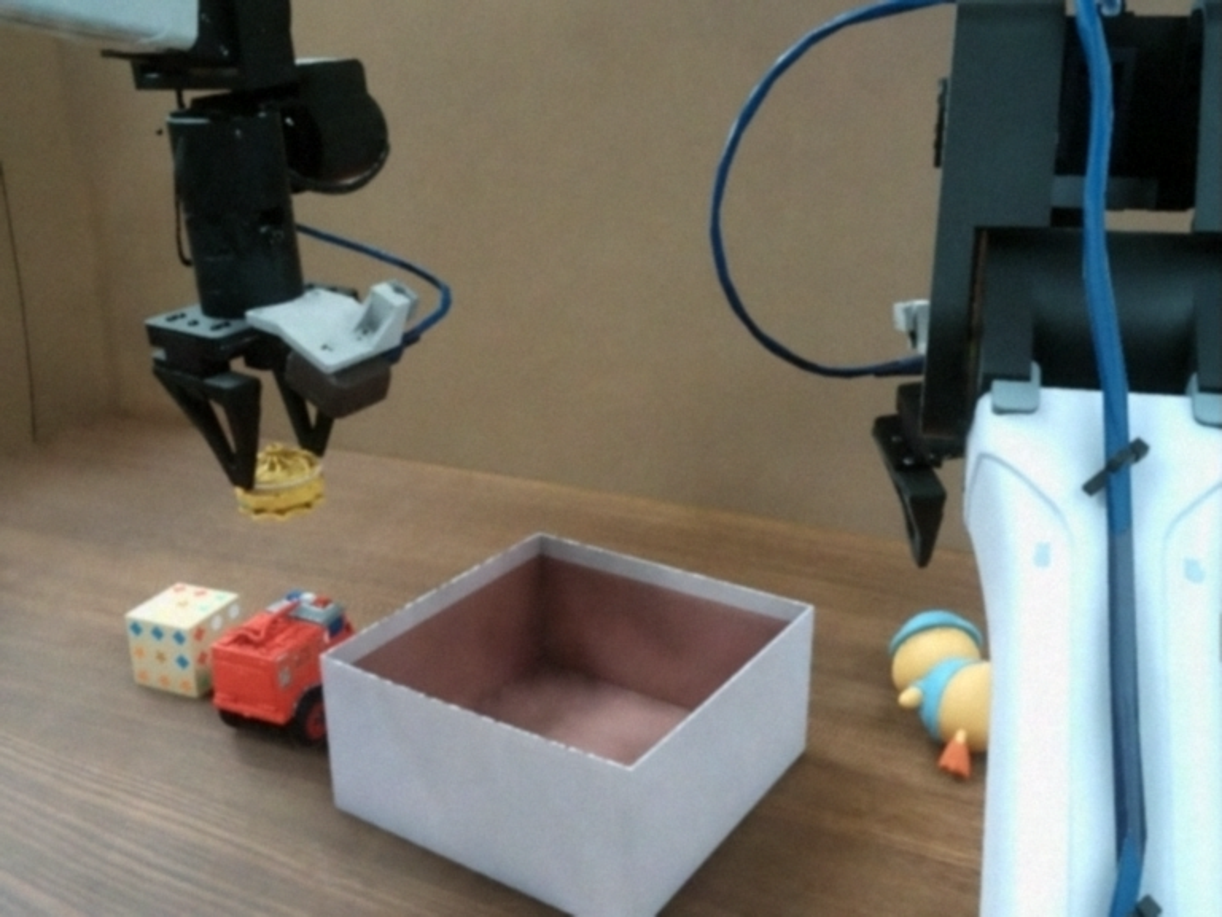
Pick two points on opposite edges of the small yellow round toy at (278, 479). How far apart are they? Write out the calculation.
True size ≈ 4.5 cm
Edge pixels: (275, 444), (283, 520)
Apparent size = √((283 − 275)² + (520 − 444)²) = 76 px
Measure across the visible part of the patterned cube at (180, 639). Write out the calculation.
True size ≈ 6.9 cm
Edge pixels: (170, 692), (191, 585)
Apparent size = √((191 − 170)² + (692 − 585)²) = 109 px
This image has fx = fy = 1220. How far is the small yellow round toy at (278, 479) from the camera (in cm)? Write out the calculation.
Distance from the camera = focal length × true size / apparent size = 1220 × 4.5 / 76 = 72.2 cm
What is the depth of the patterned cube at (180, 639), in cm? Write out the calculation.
Distance from the camera = focal length × true size / apparent size = 1220 × 6.9 / 109 = 77.2 cm
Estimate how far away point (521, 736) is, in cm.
55.2
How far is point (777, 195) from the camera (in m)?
0.939
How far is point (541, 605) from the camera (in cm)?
78.0
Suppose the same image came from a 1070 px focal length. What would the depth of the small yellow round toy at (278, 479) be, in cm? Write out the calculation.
Distance from the camera = focal length × true size / apparent size = 1070 × 4.5 / 76 = 63.4 cm
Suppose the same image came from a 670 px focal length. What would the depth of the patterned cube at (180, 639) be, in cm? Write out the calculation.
Distance from the camera = focal length × true size / apparent size = 670 × 6.9 / 109 = 42.4 cm
